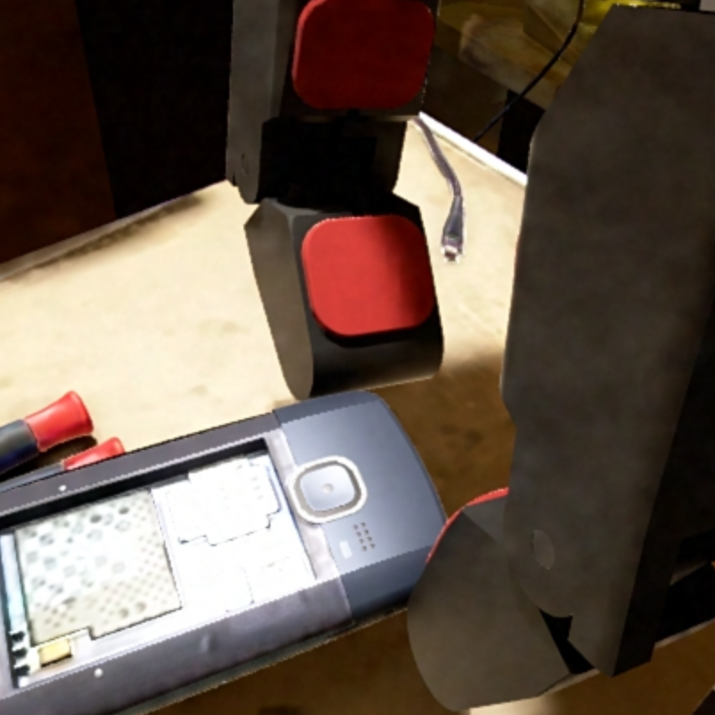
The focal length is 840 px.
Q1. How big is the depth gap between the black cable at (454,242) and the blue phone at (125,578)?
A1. 18 cm.

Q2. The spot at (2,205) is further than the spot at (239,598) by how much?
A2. 64 cm.

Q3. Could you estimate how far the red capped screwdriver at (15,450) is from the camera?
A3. 27 cm.

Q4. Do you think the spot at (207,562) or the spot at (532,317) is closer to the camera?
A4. The spot at (532,317).

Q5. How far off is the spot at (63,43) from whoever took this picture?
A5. 76 cm.

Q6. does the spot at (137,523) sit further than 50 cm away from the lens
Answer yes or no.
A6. No.

